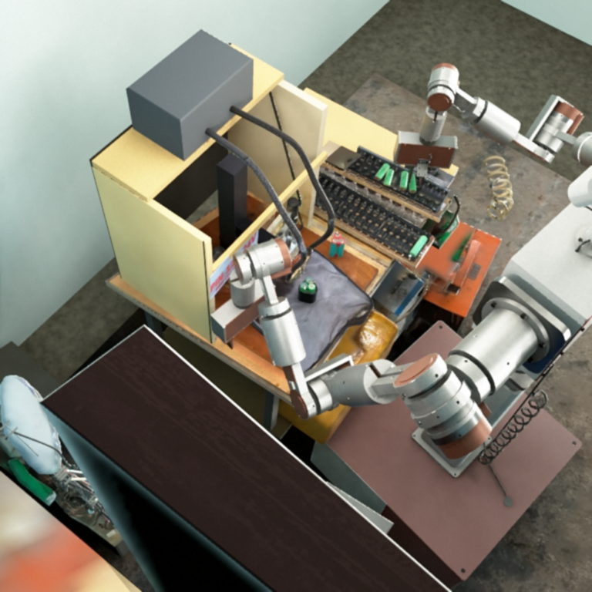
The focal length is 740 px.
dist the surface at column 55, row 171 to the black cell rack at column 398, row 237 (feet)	3
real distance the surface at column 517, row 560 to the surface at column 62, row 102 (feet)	6
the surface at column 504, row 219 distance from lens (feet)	10
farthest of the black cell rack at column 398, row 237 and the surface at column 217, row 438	black cell rack at column 398, row 237
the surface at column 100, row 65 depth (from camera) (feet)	7
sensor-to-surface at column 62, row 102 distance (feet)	7
